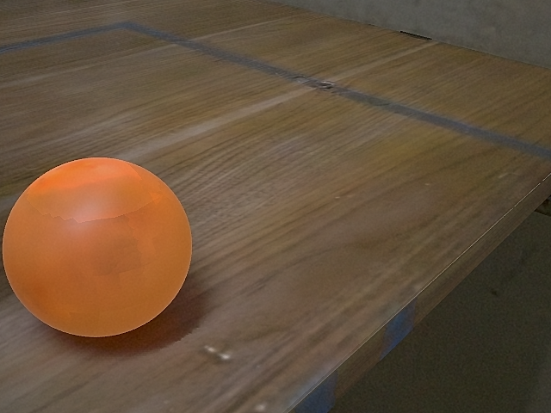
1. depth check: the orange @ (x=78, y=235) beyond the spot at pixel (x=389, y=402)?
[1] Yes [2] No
[2] No
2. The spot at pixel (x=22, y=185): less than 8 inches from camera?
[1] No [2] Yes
[1] No
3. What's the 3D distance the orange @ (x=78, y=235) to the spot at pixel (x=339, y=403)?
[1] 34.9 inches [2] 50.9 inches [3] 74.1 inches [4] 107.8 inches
[1] 34.9 inches
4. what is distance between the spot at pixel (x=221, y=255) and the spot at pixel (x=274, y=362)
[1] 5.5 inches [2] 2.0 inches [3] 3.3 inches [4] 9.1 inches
[3] 3.3 inches
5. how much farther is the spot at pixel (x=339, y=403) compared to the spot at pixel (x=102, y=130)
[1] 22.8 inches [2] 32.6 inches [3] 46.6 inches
[1] 22.8 inches
